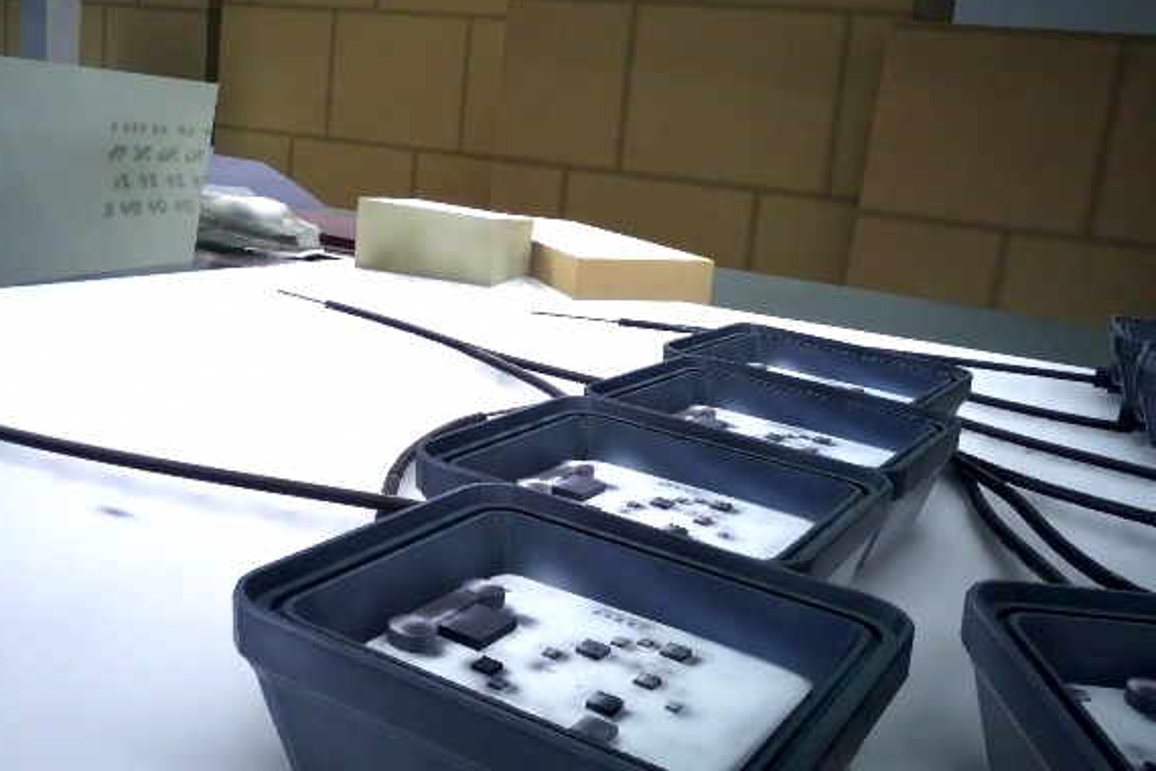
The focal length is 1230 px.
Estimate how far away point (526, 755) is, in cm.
20.9
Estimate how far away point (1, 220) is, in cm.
84.1
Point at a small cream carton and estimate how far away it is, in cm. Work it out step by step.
Location: (483, 240)
Opposite edges: (357, 229), (531, 254)
Size in the image = √((531 - 357)² + (254 - 229)²) = 176 px
Real size ≈ 15.0 cm
Distance = focal length × real size / size in the image = 1230 × 15.0 / 176 = 104.8 cm
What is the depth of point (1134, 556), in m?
0.46
